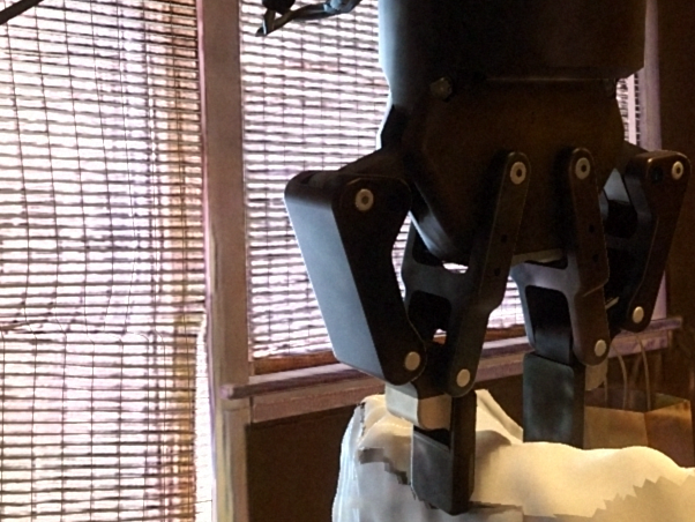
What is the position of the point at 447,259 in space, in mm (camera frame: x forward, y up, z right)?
(287, 1, 29)

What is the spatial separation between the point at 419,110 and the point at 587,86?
0.06 metres

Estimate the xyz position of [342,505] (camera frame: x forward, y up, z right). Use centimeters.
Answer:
(40.0, -9.8, -0.2)

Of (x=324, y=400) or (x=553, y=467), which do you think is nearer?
(x=553, y=467)

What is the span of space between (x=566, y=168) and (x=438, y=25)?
5.8cm

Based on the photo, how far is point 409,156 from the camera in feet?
0.86

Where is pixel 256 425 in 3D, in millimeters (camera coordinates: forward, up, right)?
(1904, -313, -172)

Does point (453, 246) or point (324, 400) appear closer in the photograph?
point (453, 246)

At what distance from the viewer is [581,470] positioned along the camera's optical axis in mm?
276

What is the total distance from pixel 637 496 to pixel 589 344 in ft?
0.20

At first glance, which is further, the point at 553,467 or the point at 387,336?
the point at 553,467

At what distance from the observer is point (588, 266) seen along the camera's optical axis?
291 millimetres

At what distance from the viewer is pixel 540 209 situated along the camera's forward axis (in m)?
0.29

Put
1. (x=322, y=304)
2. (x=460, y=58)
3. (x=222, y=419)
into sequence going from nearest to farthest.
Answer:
(x=460, y=58) → (x=322, y=304) → (x=222, y=419)

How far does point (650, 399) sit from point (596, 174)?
123.4 cm

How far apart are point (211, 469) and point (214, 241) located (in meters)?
0.42

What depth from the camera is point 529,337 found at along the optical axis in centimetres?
32.2

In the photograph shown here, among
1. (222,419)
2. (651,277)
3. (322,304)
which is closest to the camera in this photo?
(322,304)

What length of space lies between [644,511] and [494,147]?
102 millimetres

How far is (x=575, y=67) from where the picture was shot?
0.825 feet

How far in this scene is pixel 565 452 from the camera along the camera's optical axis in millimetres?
293

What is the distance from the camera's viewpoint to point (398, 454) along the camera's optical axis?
32.8cm

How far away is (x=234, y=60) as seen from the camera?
1.85m
